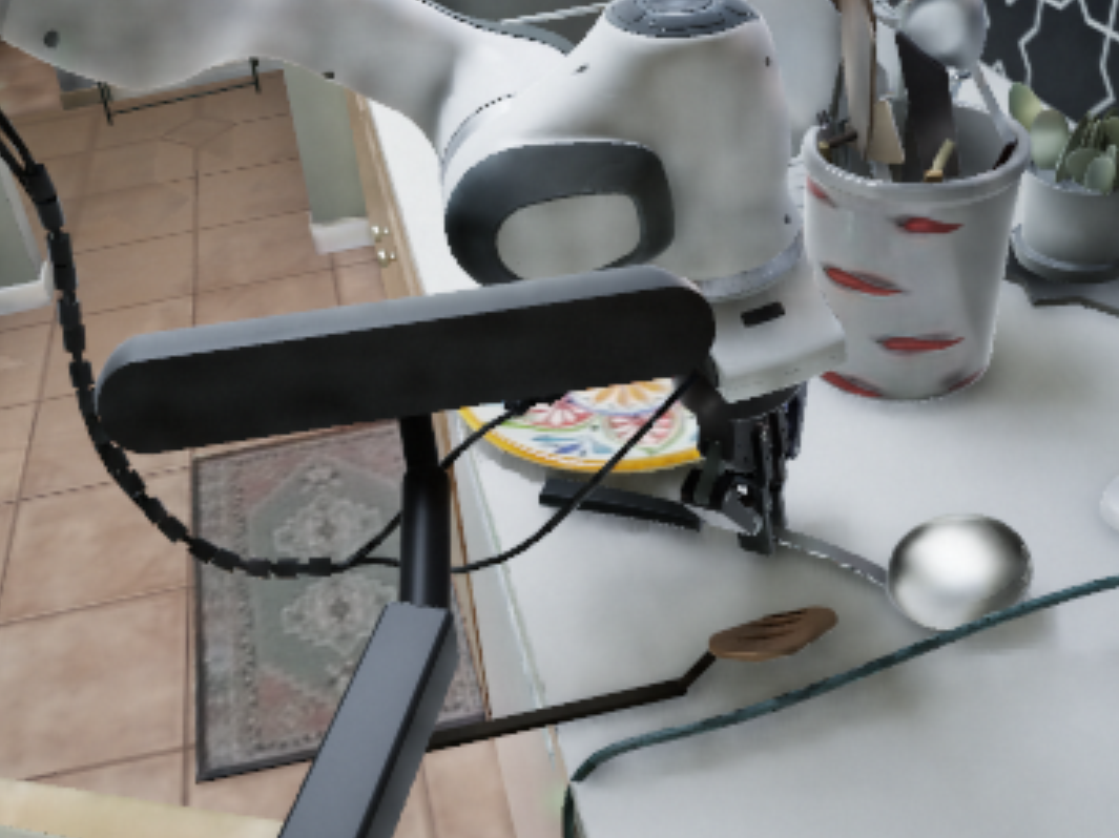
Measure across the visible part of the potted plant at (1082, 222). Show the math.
Physical span ≈ 12.3 cm
Opposite edges: (1082, 119), (1082, 282)
Apparent span = 282 - 119 = 163 px
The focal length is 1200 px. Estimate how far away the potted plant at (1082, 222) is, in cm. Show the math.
Distance from the camera = focal length * physical span / apparent span = 1200 * 12.3 / 163 = 90.6 cm
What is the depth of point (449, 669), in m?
0.301
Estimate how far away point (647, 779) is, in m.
0.642
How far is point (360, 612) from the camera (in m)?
2.099
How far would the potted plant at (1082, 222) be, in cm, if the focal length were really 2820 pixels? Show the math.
Distance from the camera = focal length * physical span / apparent span = 2820 * 12.3 / 163 = 212.8 cm
